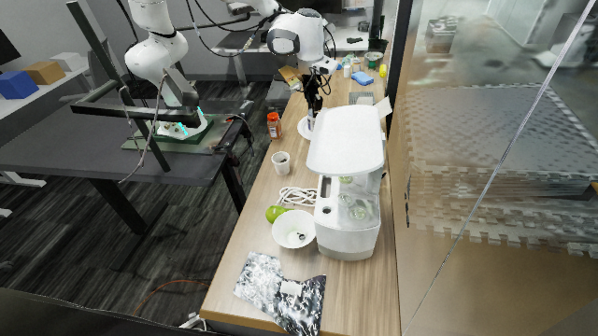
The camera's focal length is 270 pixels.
Operator: What is the Euclidean distance between the white bowl at [299, 222] and the marbled bag at [264, 282]? Tell me briefly.
Robot: roughly 7.3 inches
Operator: Could you estimate how far the white cup at [277, 158] is from the camera? Tell me briefly.
Robot: It's about 37.8 inches away.
Operator: Depth order question: does the marbled bag at [264, 282] come after the surface at [157, 234] going away from the camera?
Robot: no
Operator: Tell me the distance from the viewpoint to the white planter machine at [340, 153]. Tell me briefly.
Robot: Its depth is about 21.5 inches.
Operator: How far away does the red-lidded spice jar at [274, 134] sit from the point where this was shot? Tell me briefly.
Robot: It's 43.1 inches away.
